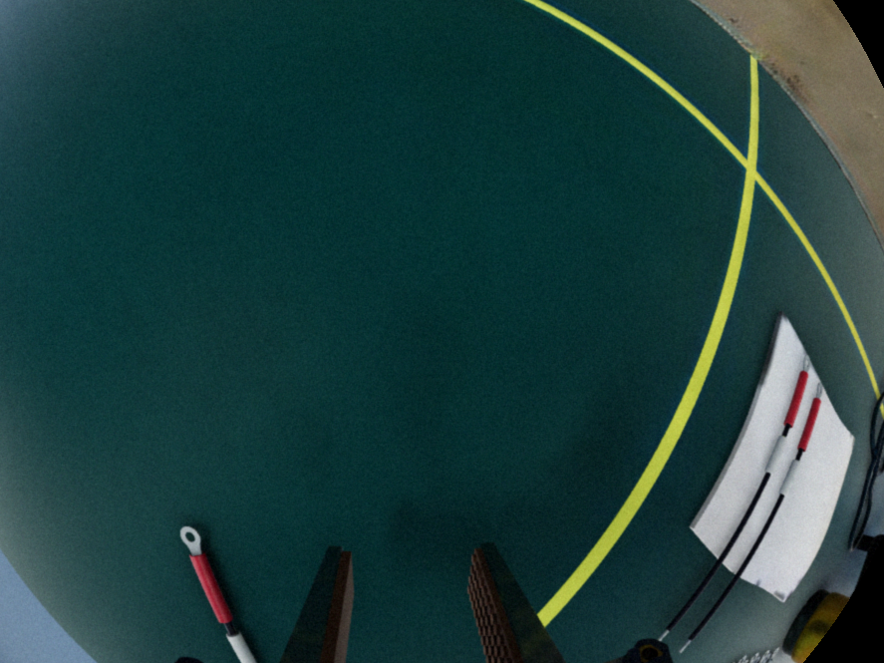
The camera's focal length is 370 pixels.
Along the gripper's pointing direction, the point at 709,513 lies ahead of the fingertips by 26 mm.
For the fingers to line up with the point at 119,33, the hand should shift 228 mm to the left.
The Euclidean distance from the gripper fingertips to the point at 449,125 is 187 mm.
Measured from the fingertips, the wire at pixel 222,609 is 102 mm away.
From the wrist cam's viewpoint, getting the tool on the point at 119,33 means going up.
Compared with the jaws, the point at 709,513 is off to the right.
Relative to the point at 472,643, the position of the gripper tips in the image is higher.
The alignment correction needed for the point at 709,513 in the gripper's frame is 165 mm to the right and 24 mm down.
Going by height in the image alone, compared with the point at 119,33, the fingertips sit lower.
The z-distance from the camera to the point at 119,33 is 185 mm.
